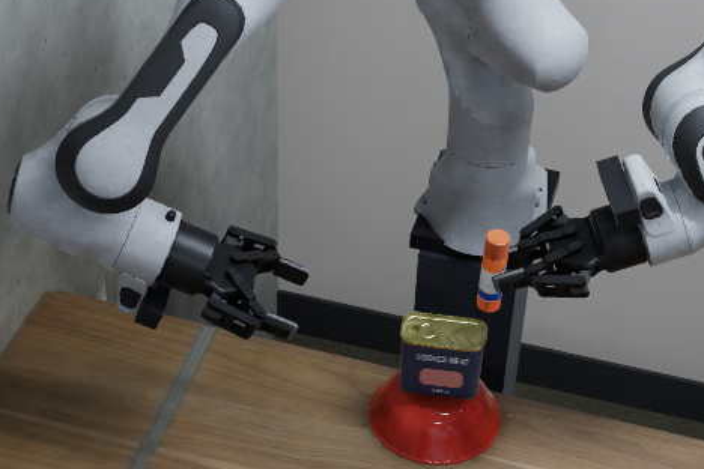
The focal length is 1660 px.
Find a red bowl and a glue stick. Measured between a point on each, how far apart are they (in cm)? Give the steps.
Red bowl: at (429, 426), depth ~ 197.5 cm
Glue stick: at (488, 266), depth ~ 185.1 cm
Gap across the image ~ 20.2 cm
Depth gap = 197.5 - 185.1 = 12.4 cm
Total distance = sqrt(gap across the image**2 + depth gap**2) = sqrt(20.2**2 + 12.4**2) = 23.7 cm
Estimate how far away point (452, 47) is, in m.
2.10
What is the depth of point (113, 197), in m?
1.68
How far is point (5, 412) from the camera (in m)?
1.98
